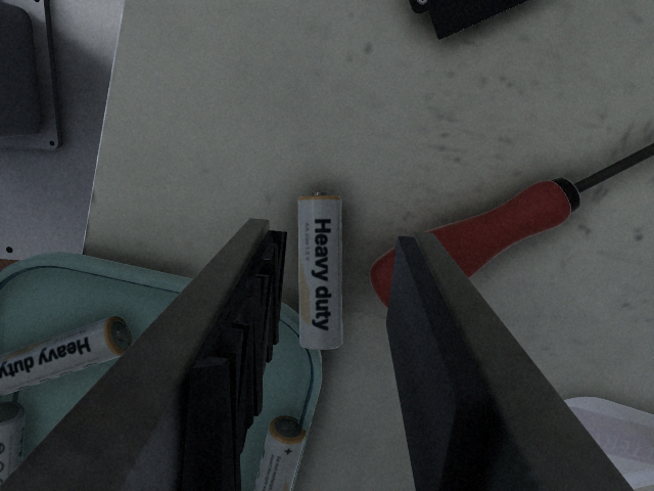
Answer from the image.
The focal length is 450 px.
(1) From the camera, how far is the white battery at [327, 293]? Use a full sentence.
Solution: The distance between the camera and the white battery at [327, 293] comes out to 142 millimetres.
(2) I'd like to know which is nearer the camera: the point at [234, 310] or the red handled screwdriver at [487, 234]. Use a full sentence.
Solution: Between the point at [234, 310] and the red handled screwdriver at [487, 234], the one closer to the camera is the point at [234, 310].
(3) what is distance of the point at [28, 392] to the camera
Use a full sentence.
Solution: The camera is separated from the point at [28, 392] by 173 millimetres.
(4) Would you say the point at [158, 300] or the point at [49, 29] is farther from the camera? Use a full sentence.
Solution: Of the point at [158, 300] and the point at [49, 29], the one with the larger depth is the point at [49, 29].
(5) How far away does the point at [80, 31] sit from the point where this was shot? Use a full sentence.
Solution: The estimated depth of the point at [80, 31] from the camera is 565 millimetres.
